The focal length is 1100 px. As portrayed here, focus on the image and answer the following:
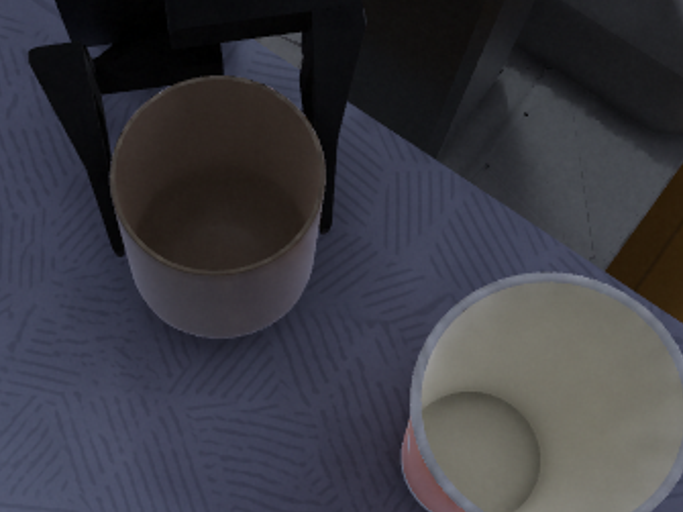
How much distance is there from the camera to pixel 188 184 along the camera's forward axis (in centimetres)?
47.8

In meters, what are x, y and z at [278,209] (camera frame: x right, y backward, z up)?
(-0.028, -0.482, 0.020)

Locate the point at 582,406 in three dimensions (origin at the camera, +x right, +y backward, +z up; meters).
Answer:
(0.090, -0.427, -0.057)

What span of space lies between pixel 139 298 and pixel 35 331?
1.92 inches

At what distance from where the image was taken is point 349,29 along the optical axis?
41.0 cm

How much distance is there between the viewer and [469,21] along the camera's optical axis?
2.766ft

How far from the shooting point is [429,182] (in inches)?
20.29

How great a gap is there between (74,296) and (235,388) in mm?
84

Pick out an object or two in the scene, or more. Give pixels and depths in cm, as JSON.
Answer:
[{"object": "taupe cylindrical container", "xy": [184, 164], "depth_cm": 46.0}]

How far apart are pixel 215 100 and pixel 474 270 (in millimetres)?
156

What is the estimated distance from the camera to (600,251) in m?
1.067

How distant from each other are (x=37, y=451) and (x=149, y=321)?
0.076m

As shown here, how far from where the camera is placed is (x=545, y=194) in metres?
1.079

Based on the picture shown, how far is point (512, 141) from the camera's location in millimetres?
1092

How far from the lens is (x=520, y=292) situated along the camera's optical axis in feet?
1.208
